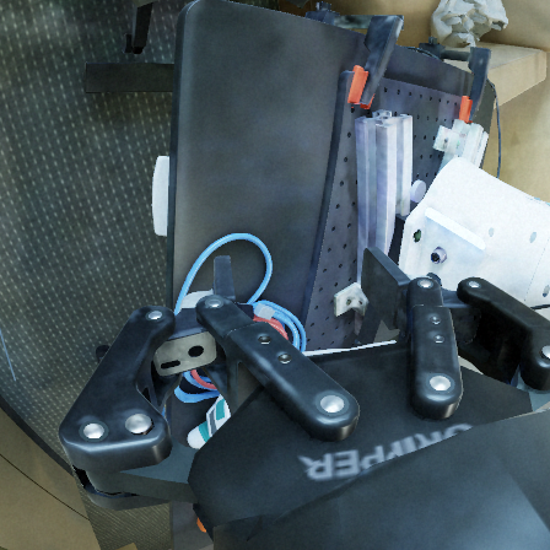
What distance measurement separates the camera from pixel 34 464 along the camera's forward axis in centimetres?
95.7

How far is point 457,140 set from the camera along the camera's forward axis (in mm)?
471

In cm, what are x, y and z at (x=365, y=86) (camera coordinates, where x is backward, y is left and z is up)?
(-32.2, -9.1, 17.3)

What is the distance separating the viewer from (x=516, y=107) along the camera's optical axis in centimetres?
113.1

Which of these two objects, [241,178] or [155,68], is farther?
[155,68]

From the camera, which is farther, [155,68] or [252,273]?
[155,68]

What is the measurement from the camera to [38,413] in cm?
109.2

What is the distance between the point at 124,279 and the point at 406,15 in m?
1.06

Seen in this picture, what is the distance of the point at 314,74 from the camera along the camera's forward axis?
31.1 centimetres

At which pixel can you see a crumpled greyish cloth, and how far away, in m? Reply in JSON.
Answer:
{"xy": [481, 10], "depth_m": 0.718}

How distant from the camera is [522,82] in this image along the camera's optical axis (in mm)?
749

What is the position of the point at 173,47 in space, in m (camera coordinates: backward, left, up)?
(-0.809, 0.246, 0.571)

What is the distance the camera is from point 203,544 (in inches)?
28.79

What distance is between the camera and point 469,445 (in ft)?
0.14

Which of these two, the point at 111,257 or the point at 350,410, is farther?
the point at 111,257

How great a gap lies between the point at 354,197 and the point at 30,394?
1.19 metres

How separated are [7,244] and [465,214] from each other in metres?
0.97

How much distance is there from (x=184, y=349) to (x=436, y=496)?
3.61 inches
